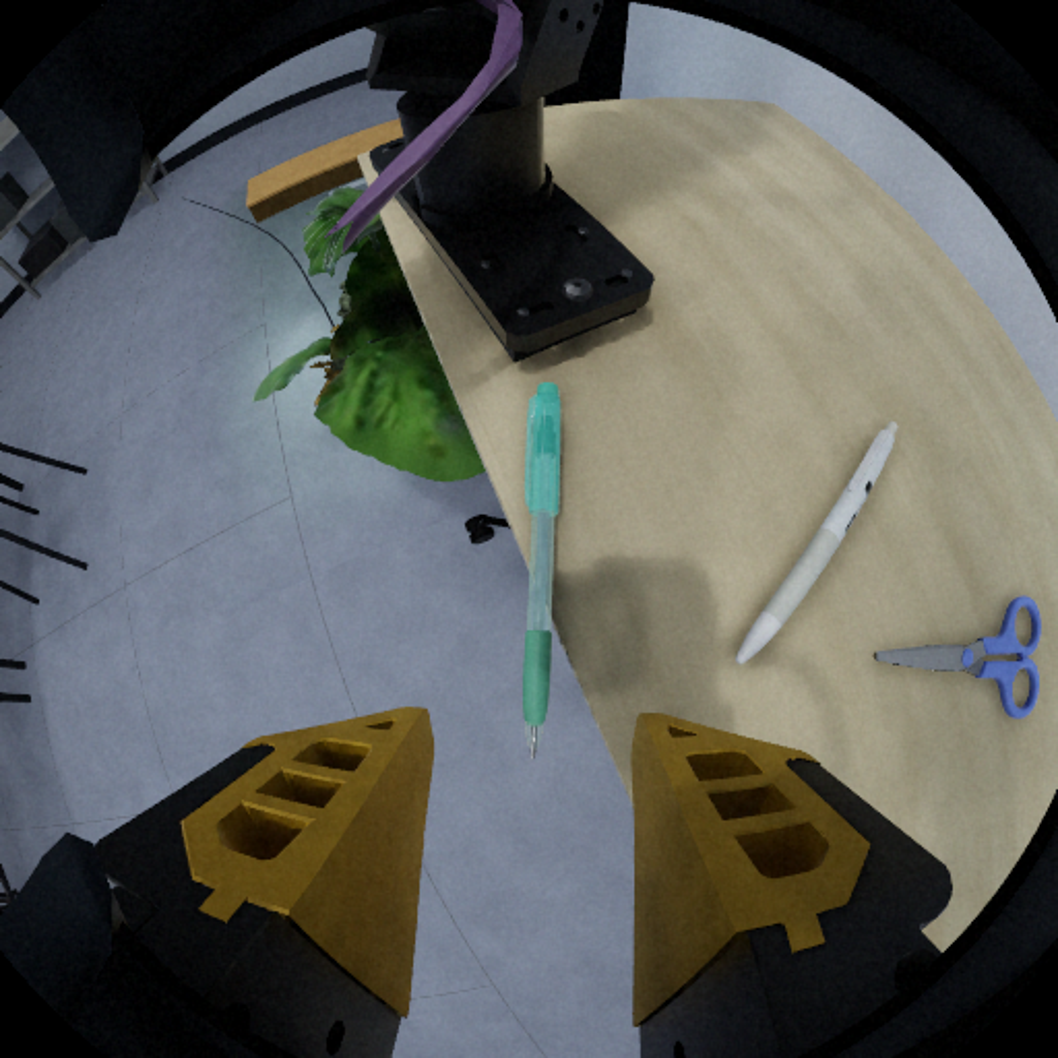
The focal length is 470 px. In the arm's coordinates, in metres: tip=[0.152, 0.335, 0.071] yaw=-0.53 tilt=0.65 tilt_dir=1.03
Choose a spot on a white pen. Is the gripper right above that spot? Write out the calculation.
White pen: at (790, 589)
Going straight down, the gripper lands at: (536, 702)
Error right in the picture ≈ 0.091 m
Error up in the picture ≈ 0.037 m
Picture right, in the arm's axes = (cos(yaw), sin(yaw)) = (cos(-0.53), sin(-0.53)) = (0.863, -0.506)
Picture up, in the arm's axes = (-sin(yaw), cos(yaw)) = (0.506, 0.863)
Move = error right · picture right + error up · picture up = 0.091 · (0.863, -0.506) + 0.037 · (0.506, 0.863) = (0.097, -0.014) m
Goal = tip + move = (0.152, 0.335) + (0.097, -0.014) = (0.249, 0.321) m
Distance to move = √(0.097² + (-0.014)²) = 0.098 m
Lined up (within 0.02 m)? 0.098 ≥ 0.02, so no
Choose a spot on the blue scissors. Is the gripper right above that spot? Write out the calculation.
Blue scissors: at (912, 658)
Going straight down, the gripper lands at: (536, 702)
Error right in the picture ≈ 0.159 m
Error up in the picture ≈ 0.006 m
Picture right, in the arm's axes = (cos(yaw), sin(yaw)) = (cos(-0.53), sin(-0.53)) = (0.863, -0.506)
Picture up, in the arm's axes = (-sin(yaw), cos(yaw)) = (0.506, 0.863)
Move = error right · picture right + error up · picture up = 0.159 · (0.863, -0.506) + 0.006 · (0.506, 0.863) = (0.140, -0.075) m
Goal = tip + move = (0.152, 0.335) + (0.140, -0.075) = (0.292, 0.260) m
Distance to move = √(0.140² + (-0.075)²) = 0.159 m
Lined up (within 0.02 m)? 0.159 ≥ 0.02, so no
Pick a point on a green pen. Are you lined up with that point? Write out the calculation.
Green pen: at (544, 437)
Going straight down, the gripper lands at: (536, 702)
Error right in the picture ≈ 0.001 m
Error up in the picture ≈ 0.092 m
Picture right, in the arm's axes = (cos(yaw), sin(yaw)) = (cos(-0.53), sin(-0.53)) = (0.863, -0.506)
Picture up, in the arm's axes = (-sin(yaw), cos(yaw)) = (0.506, 0.863)
Move = error right · picture right + error up · picture up = 0.001 · (0.863, -0.506) + 0.092 · (0.506, 0.863) = (0.047, 0.079) m
Goal = tip + move = (0.152, 0.335) + (0.047, 0.079) = (0.199, 0.414) m
Distance to move = √(0.047² + 0.079²) = 0.092 m
Lined up (within 0.02 m)? 0.092 ≥ 0.02, so no
